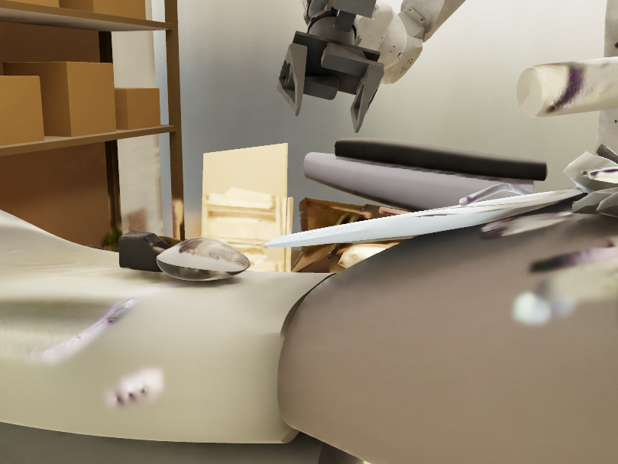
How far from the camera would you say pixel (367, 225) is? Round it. 0.53 m
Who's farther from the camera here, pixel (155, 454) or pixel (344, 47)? Pixel (344, 47)
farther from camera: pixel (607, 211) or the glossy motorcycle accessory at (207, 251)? The glossy motorcycle accessory at (207, 251)
